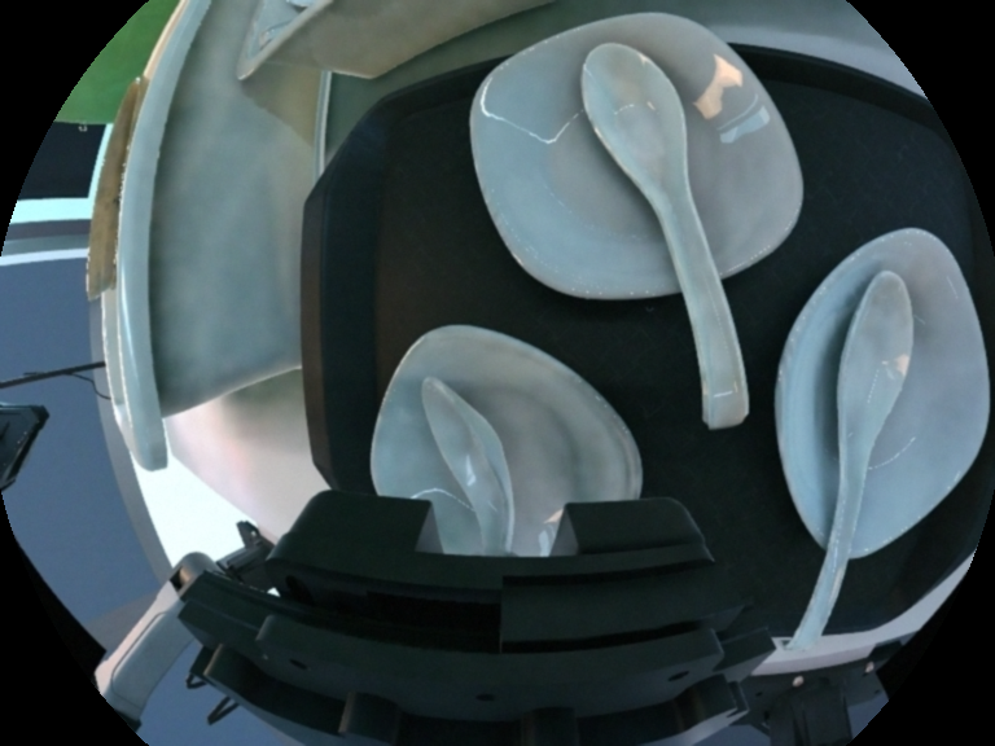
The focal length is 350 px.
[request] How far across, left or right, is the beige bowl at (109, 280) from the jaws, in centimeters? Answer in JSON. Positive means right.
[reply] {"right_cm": -34.7}
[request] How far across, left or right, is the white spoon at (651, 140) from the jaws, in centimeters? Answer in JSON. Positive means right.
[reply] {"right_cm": 6.6}
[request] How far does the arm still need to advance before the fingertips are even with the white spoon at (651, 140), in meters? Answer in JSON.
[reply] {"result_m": 0.034}
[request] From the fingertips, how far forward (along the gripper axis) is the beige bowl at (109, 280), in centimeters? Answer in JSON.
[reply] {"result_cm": 7.3}
